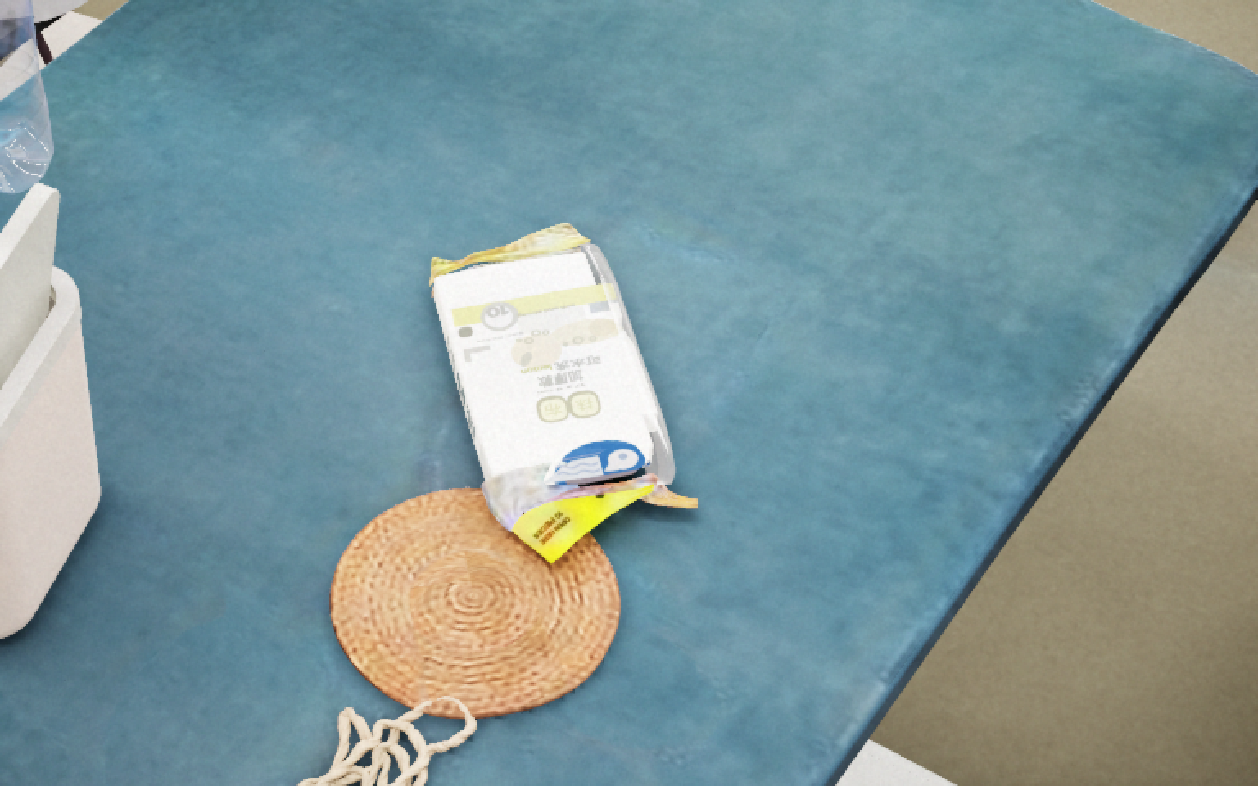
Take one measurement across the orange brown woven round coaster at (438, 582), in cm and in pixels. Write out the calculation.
True span ≈ 15.9 cm
Opposite edges: (342, 556), (600, 662)
Span in pixels = √((600 - 342)² + (662 - 556)²) = 279 px
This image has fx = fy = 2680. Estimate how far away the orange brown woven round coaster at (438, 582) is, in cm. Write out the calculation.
Distance = focal length · true span / span in pixels = 2680 · 15.9 / 279 = 152.7 cm
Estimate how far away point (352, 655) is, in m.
1.444
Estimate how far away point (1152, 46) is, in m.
1.830
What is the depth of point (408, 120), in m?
1.745
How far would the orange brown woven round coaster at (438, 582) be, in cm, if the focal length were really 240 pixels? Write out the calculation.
Distance = focal length · true span / span in pixels = 240 · 15.9 / 279 = 13.7 cm
